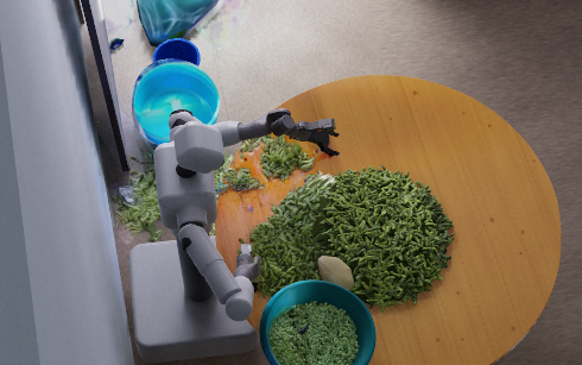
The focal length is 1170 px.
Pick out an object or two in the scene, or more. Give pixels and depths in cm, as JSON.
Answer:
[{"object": "teal basin", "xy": [329, 333], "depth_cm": 427.1}]

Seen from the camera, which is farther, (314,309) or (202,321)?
(202,321)

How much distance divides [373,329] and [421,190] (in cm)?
66.3

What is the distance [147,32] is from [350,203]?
1733 mm

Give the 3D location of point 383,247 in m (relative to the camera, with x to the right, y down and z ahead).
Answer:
(0.345, 0.245, 4.405)

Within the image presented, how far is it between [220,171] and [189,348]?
949mm

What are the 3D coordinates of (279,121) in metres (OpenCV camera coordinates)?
(-0.042, -0.223, 4.308)

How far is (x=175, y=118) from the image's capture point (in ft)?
13.555

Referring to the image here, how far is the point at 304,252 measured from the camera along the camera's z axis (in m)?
4.406

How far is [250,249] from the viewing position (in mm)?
4288

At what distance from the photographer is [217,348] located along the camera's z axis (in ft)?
16.196

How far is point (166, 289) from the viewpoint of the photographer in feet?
16.197

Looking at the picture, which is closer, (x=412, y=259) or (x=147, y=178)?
(x=412, y=259)

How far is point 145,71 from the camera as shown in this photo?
17.767 ft

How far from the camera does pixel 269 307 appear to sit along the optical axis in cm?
422.6

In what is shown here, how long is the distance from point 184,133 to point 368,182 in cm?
100.6

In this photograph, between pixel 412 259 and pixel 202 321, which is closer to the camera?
pixel 412 259

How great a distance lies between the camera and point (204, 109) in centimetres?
559.8
